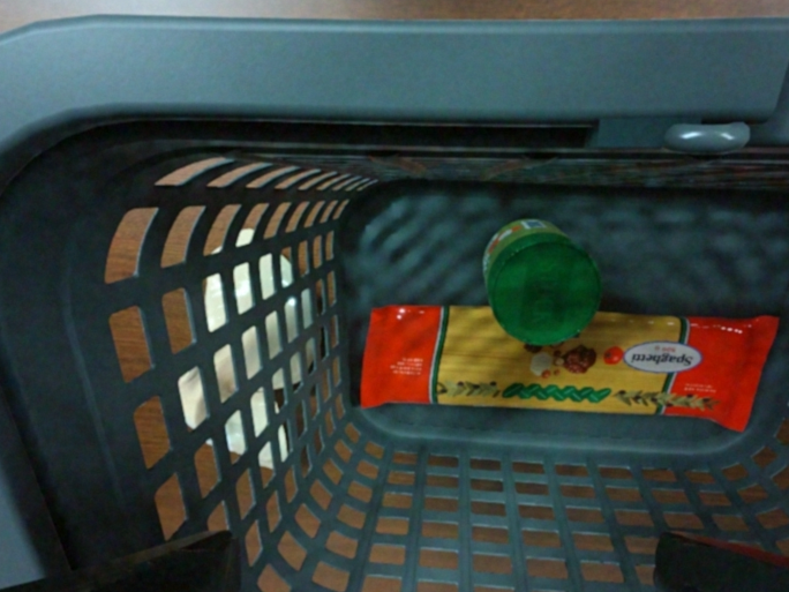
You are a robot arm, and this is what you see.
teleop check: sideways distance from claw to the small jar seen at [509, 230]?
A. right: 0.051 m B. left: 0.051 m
A
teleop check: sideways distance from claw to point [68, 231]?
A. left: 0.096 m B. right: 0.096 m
A
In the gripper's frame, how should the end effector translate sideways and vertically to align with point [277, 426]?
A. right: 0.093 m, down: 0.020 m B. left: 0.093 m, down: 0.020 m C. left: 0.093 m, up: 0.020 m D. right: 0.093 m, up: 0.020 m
B
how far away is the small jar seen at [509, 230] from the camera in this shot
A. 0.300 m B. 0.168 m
A
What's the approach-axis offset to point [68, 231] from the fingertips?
0.016 m
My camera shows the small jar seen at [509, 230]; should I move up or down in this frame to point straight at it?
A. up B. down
A
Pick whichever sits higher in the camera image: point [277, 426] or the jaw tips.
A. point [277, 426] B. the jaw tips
A
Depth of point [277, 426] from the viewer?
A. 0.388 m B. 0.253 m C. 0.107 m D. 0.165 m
B
